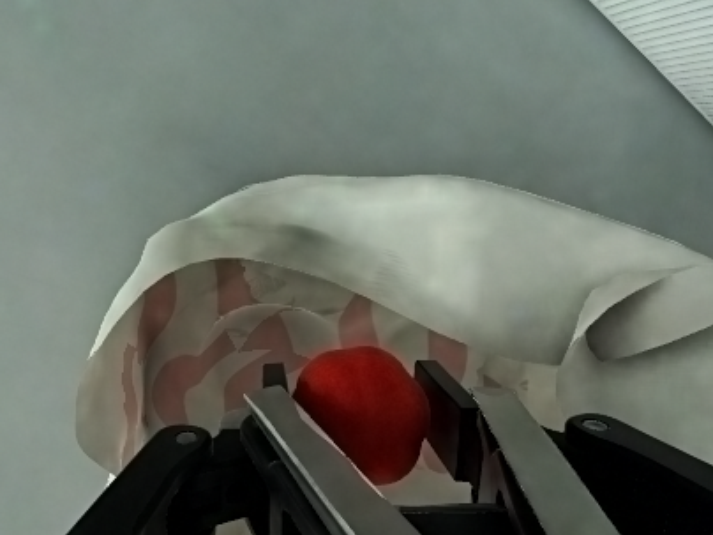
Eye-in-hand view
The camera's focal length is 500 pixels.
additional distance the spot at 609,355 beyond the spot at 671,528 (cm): 7
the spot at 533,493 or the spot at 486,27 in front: spot at 533,493
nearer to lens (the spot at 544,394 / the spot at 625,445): spot at 625,445
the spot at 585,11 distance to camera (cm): 30
